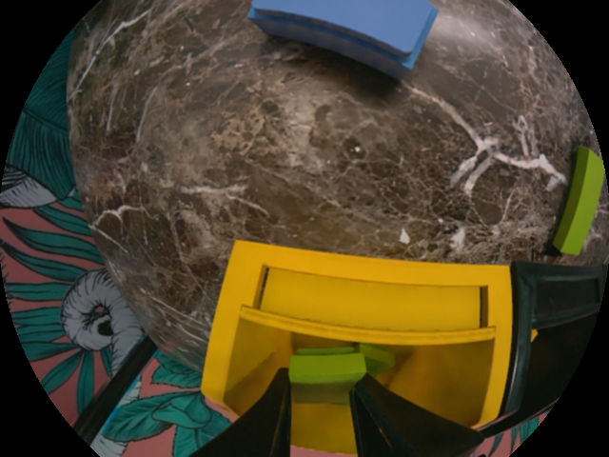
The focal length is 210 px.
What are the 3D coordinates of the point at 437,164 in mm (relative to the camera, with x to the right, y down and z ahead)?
(58, -28, 77)

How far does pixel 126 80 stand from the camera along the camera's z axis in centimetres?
8.6

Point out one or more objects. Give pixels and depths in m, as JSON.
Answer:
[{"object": "green toy brick", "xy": [330, 374], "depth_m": 0.069}]

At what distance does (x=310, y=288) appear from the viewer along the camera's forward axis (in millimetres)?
75

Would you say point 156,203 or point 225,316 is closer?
point 225,316

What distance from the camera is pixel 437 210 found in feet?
0.280

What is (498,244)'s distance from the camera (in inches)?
3.23

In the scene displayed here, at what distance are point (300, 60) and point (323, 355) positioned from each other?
12.5 centimetres

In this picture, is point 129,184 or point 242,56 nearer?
point 242,56

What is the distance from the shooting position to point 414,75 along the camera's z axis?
0.204 feet

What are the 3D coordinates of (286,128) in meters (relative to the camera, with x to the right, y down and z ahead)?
(-0.008, -0.044, 0.086)

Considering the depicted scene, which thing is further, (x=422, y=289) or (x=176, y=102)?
(x=176, y=102)

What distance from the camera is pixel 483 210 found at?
0.078 m

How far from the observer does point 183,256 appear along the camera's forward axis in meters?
0.141

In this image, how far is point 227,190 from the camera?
10.7 centimetres

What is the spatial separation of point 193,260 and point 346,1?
16.8cm

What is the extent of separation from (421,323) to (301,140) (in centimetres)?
8.8

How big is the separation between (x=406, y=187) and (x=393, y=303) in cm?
5.0
